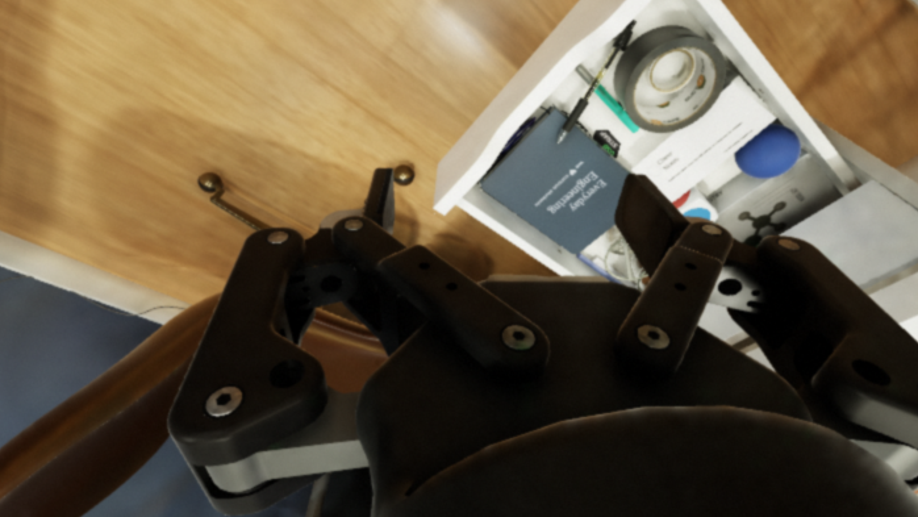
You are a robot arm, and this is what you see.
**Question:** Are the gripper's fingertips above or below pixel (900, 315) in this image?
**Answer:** above

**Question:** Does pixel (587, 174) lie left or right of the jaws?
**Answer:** right

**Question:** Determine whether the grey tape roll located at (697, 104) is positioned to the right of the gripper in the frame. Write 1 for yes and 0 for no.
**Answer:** 1

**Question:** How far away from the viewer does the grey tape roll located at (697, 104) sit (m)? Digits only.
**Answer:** 0.451

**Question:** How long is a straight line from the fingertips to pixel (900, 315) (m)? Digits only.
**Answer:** 0.413

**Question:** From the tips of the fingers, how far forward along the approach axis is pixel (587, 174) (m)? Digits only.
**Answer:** 0.317

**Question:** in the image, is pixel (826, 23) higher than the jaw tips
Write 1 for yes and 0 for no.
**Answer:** 1

